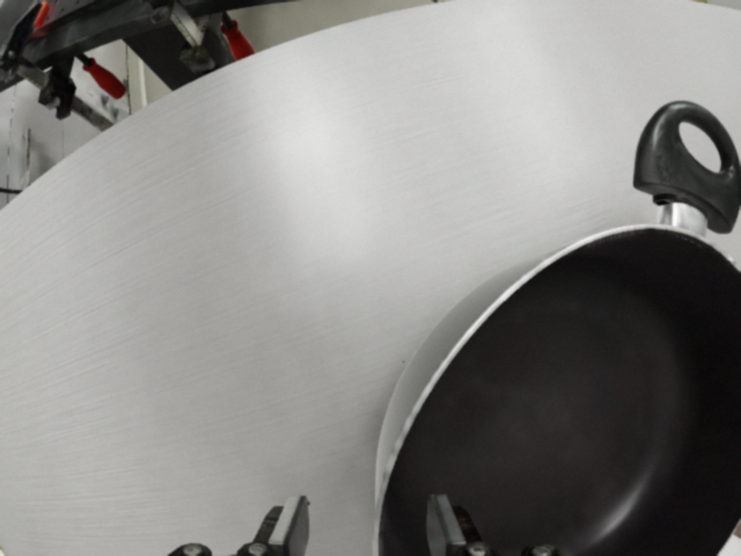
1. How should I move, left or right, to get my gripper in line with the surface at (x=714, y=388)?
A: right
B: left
A
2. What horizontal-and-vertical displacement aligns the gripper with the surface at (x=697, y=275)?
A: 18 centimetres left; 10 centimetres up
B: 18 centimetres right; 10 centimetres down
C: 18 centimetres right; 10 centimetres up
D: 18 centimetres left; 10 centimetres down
C
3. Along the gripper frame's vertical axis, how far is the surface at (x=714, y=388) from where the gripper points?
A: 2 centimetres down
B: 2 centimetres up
B
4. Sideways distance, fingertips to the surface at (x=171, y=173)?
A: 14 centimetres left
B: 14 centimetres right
A
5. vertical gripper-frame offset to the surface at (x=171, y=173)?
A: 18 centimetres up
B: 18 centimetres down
A
